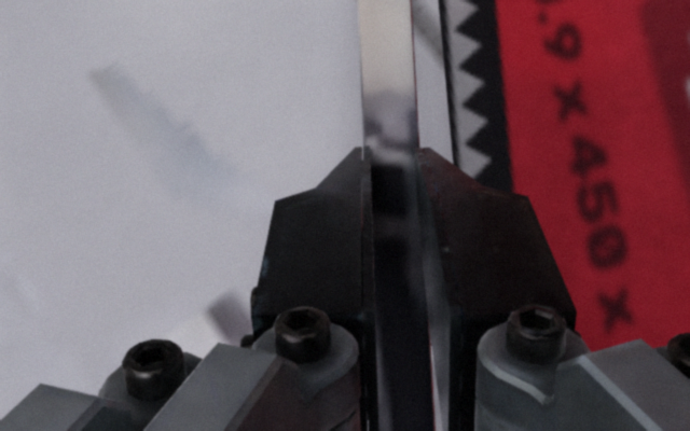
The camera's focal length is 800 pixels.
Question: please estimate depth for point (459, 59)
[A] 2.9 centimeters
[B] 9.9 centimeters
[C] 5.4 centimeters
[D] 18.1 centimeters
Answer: [D]

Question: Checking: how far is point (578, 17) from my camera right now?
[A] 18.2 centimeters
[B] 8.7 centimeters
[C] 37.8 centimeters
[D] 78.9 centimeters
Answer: [A]

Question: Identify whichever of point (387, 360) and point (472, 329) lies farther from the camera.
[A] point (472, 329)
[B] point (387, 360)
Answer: [B]

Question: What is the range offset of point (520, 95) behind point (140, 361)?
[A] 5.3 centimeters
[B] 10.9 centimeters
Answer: [B]

